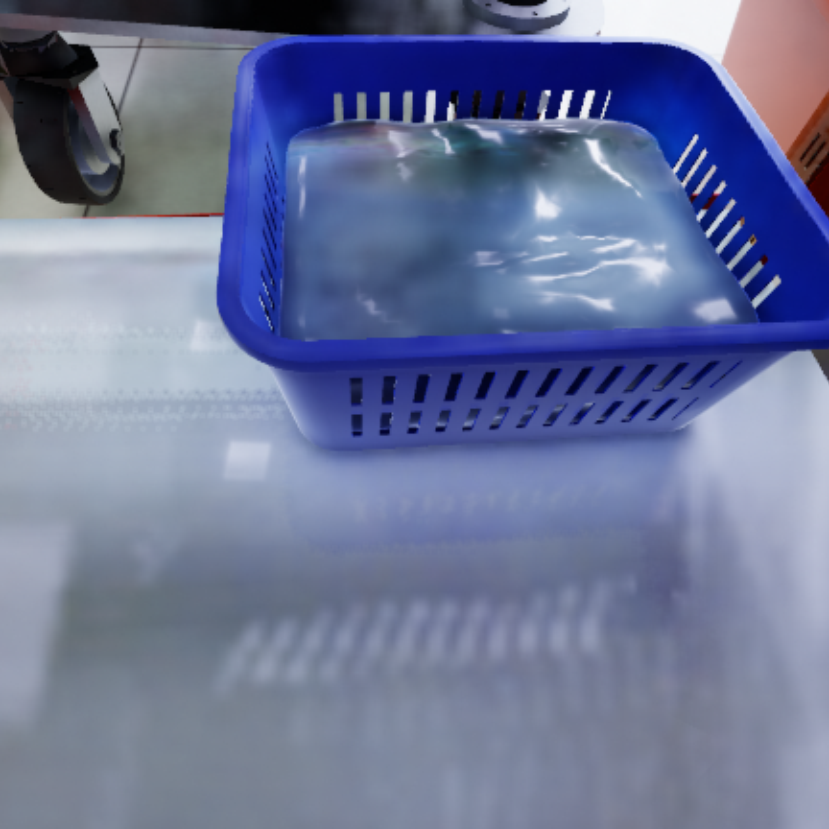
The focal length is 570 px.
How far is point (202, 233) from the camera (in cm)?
44.1
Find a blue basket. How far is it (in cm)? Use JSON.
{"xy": [822, 309], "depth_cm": 28.3}
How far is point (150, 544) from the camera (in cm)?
31.2
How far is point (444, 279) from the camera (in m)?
0.314
